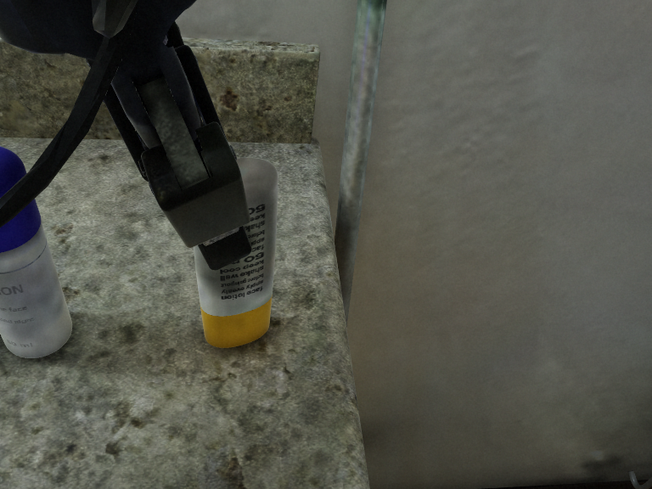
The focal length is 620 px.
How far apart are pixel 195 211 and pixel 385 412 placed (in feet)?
2.31

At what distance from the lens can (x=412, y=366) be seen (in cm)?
77.1

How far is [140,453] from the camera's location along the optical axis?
0.30m

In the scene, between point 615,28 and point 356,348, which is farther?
point 356,348

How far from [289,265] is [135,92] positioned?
8.71 inches

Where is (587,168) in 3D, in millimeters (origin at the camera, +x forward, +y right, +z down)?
(556, 235, -68)

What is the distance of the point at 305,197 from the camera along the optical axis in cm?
44.6

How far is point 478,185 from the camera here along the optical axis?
55.8cm

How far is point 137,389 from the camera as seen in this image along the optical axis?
32.7 cm

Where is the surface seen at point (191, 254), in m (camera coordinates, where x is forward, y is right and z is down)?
(0.397, -0.087, 0.006)

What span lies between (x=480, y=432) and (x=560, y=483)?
297 mm

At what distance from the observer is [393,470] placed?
0.99 metres

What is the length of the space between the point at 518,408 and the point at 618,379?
14.0cm

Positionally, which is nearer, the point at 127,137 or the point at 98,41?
the point at 98,41

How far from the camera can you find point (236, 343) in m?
0.35

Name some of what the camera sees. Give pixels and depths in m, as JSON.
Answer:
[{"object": "mop handle", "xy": [357, 106], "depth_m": 0.405}, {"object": "small bottle", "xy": [41, 309], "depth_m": 0.309}]

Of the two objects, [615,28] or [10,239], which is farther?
[615,28]

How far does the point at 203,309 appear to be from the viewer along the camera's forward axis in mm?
326
